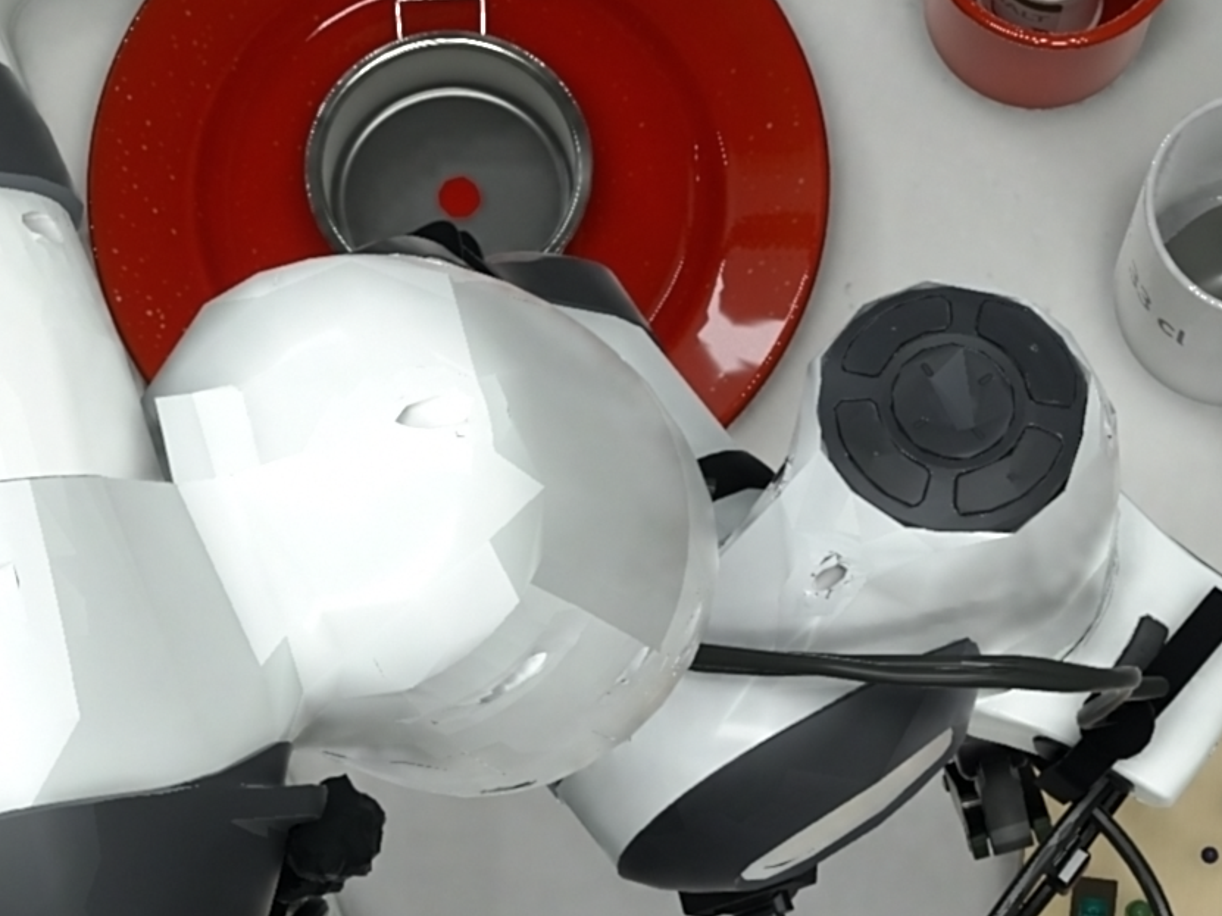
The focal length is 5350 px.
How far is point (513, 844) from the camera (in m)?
1.82
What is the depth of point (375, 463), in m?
1.06
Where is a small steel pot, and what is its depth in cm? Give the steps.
Pixel: (436, 87)
Edge pixels: (313, 124), (586, 124)
Size in pixels = 586 − 313 = 273 px
True size ≈ 9.4 cm
Depth = focal length × true size ÷ size in pixels = 5350 × 9.4 ÷ 273 = 184.2 cm
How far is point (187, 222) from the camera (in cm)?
186.2
